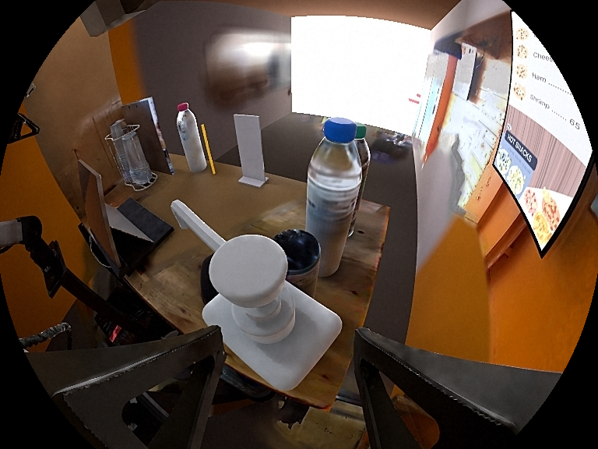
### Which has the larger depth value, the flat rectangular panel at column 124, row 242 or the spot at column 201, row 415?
flat rectangular panel at column 124, row 242

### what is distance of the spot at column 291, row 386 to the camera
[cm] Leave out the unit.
8.9

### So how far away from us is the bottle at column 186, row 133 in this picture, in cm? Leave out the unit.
42.8

